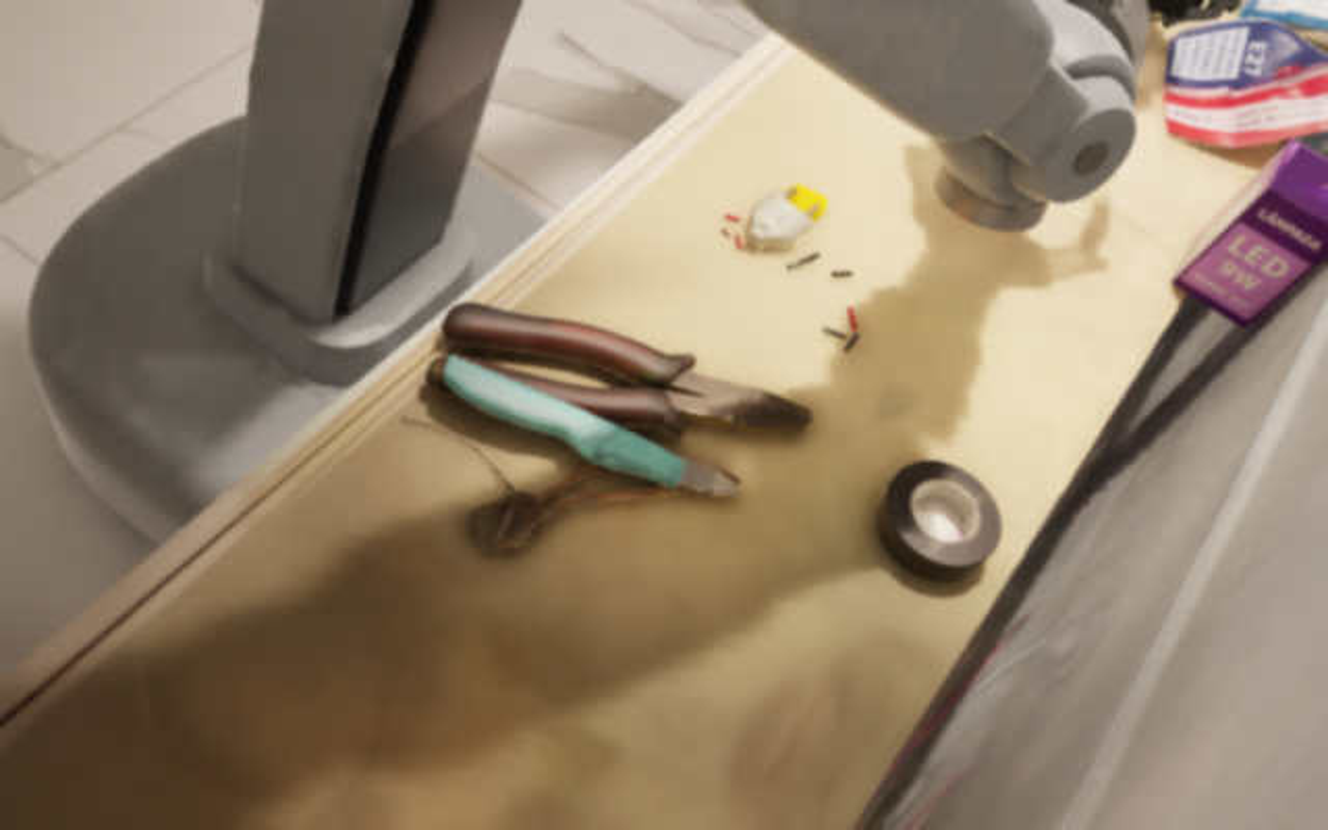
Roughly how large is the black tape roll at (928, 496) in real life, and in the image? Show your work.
Physical size ~ 6.5 cm
Opposite edges: (894, 477), (981, 564)
Size in pixels = sqrt((981 - 894)**2 + (564 - 477)**2) = 123 px
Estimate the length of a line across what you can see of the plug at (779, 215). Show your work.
Physical size ~ 3.6 cm
Opposite edges: (763, 199), (802, 238)
Size in pixels = sqrt((802 - 763)**2 + (238 - 199)**2) = 55 px
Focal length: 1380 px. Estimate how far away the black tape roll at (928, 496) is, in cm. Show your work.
Depth = focal length * physical size / size in pixels = 1380 * 6.5 / 123 = 72.9 cm
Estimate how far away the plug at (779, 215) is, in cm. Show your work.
Depth = focal length * physical size / size in pixels = 1380 * 3.6 / 55 = 90.3 cm
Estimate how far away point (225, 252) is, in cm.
138.0
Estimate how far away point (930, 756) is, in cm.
85.7
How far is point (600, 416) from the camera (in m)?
0.742
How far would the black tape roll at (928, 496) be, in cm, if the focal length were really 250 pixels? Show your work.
Depth = focal length * physical size / size in pixels = 250 * 6.5 / 123 = 13.2 cm
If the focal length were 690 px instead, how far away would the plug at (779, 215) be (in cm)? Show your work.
Depth = focal length * physical size / size in pixels = 690 * 3.6 / 55 = 45.2 cm
